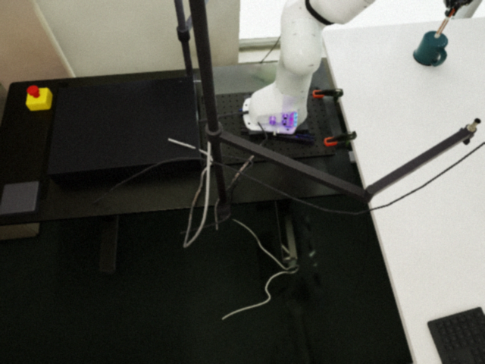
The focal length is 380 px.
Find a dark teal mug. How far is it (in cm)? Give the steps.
Position in the image: (427, 51)
Endpoints: (420, 41), (446, 57)
Span in the image = √((446 − 420)² + (57 − 41)²) = 31 px
Real span ≈ 11.8 cm
Distance from the camera = focal length × real span / span in the image = 380 × 11.8 / 31 = 144.6 cm
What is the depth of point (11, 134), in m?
1.351
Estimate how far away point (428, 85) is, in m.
1.504
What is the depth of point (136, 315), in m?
1.883
